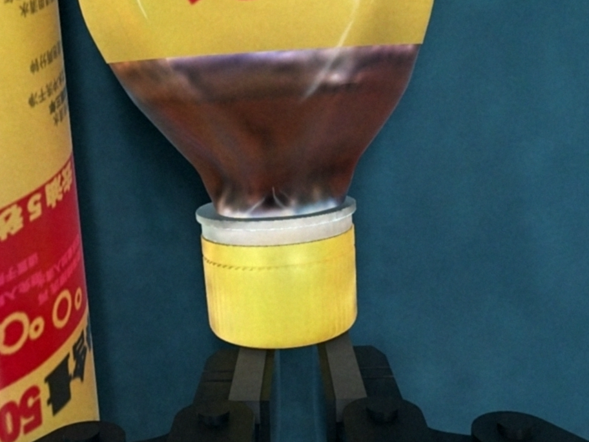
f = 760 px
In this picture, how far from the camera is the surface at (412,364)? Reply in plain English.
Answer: Roughly 7 inches from the viewpoint.
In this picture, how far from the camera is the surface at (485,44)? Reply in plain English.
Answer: Roughly 7 inches from the viewpoint.
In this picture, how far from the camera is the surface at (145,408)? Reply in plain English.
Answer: Roughly 7 inches from the viewpoint.
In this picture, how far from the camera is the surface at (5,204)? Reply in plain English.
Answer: Roughly 5 inches from the viewpoint.
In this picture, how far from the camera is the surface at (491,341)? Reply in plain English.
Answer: Roughly 7 inches from the viewpoint.
